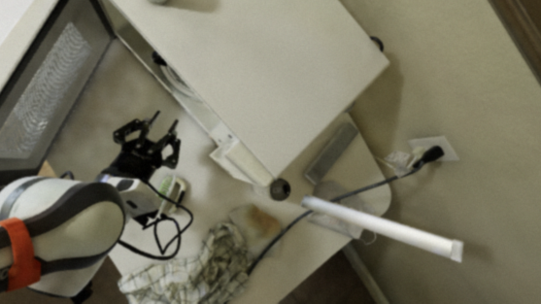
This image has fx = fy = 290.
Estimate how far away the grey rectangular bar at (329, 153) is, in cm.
91.6
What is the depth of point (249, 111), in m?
0.525
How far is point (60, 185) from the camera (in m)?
0.354
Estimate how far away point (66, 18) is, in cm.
51.9
